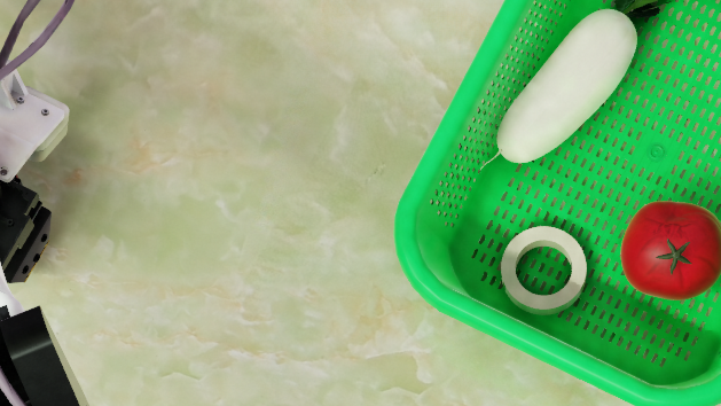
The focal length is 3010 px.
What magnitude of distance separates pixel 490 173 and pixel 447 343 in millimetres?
126

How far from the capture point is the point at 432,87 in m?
2.18

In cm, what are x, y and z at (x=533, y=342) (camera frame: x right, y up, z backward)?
(11.6, -9.3, -201.9)

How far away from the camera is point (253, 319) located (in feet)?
7.02

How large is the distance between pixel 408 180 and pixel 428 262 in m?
0.12

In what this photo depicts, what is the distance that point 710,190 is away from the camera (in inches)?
84.19

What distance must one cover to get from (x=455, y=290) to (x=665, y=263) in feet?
0.48

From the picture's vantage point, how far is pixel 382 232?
84.68 inches

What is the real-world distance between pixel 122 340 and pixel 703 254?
0.42m

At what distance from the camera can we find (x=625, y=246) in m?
2.08

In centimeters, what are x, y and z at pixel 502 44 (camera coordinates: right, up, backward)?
(9.8, 11.0, -207.7)

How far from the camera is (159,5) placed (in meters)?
2.21

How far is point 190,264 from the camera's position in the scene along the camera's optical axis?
7.066 feet

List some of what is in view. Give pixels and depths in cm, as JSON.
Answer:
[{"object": "white long vegetable", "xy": [541, 116], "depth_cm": 211.1}, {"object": "red round fruit", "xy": [694, 241], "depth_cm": 205.8}, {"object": "beige tape roll", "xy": [567, 299], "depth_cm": 210.6}]

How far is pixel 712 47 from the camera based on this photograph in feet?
7.11
